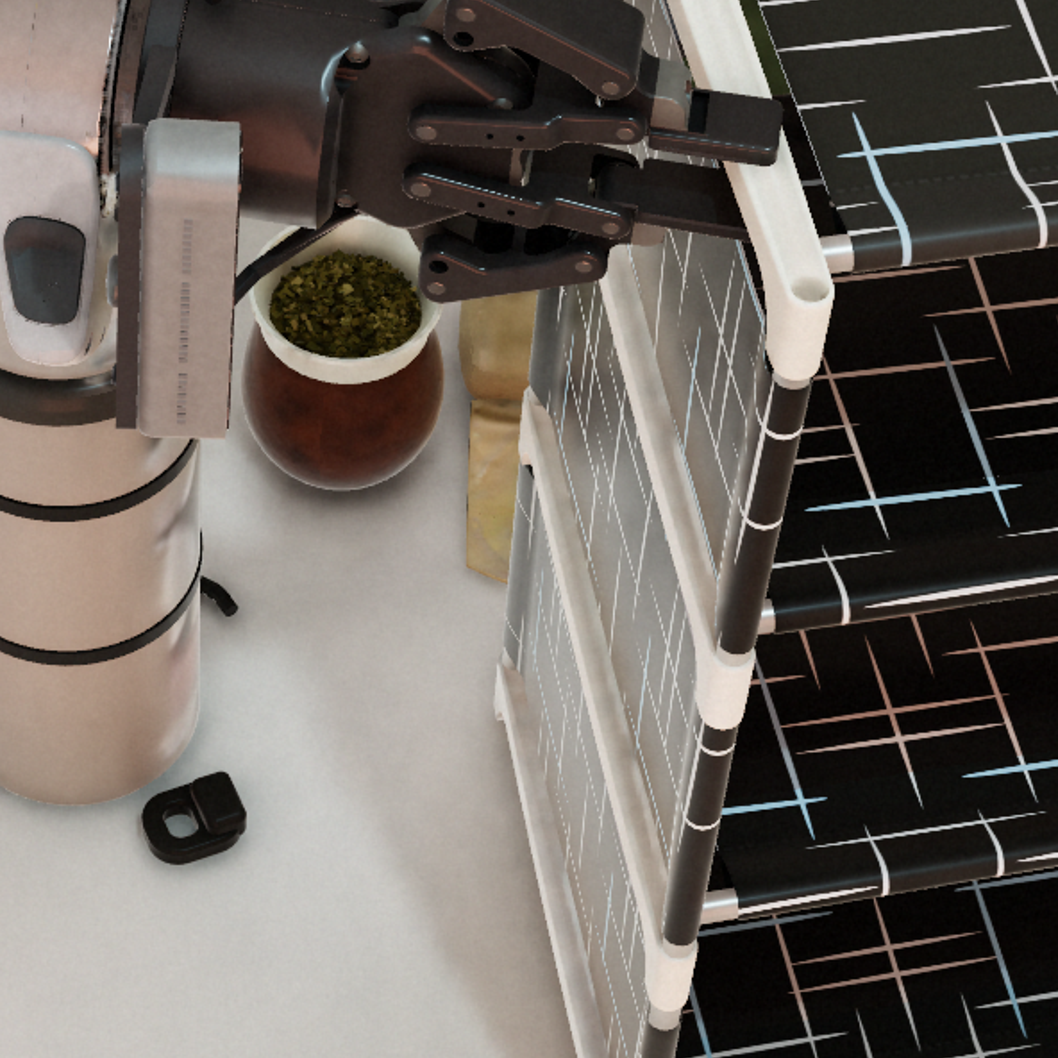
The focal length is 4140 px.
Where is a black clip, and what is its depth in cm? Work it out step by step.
Position in the image: (226, 819)
Edges: (144, 841), (242, 802)
Apparent span = √((242 − 144)² + (841 − 802)²) = 105 px
True span ≈ 4.3 cm
Depth = focal length × true span ÷ apparent span = 4140 × 4.3 ÷ 105 = 169.5 cm
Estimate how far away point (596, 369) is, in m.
1.48
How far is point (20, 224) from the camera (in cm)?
117.7
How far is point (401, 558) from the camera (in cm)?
181.8
